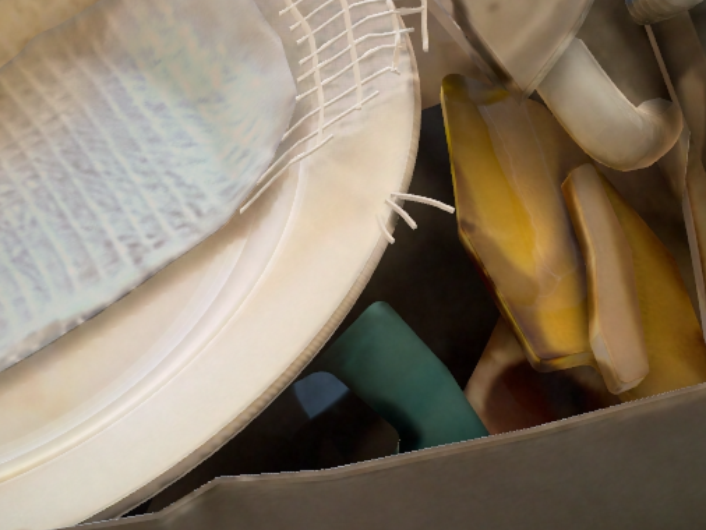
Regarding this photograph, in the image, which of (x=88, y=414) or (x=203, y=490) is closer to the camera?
(x=203, y=490)

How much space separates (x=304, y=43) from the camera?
0.61m

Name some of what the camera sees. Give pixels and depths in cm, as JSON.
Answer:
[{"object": "white mesh sheet", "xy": [214, 94], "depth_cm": 62.0}]

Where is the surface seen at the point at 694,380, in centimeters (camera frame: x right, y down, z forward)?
(7.1, 2.4, 58.7)

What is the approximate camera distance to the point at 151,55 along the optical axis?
63.6 centimetres

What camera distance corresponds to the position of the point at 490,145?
1.977 feet

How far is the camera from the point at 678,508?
1.892ft

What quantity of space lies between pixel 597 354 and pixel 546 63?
0.06 metres

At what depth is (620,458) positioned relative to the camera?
1.809ft

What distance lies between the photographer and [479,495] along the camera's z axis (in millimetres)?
549

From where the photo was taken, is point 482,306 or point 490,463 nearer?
point 490,463

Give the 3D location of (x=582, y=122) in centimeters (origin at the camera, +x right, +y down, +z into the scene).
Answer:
(4.8, -3.0, 59.0)

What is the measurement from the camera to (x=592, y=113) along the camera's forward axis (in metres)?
0.59

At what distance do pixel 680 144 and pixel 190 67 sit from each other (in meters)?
0.12

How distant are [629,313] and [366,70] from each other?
2.99 inches

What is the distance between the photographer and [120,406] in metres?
0.56

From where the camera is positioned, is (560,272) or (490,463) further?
(560,272)

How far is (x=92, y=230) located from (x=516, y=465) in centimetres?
11.8
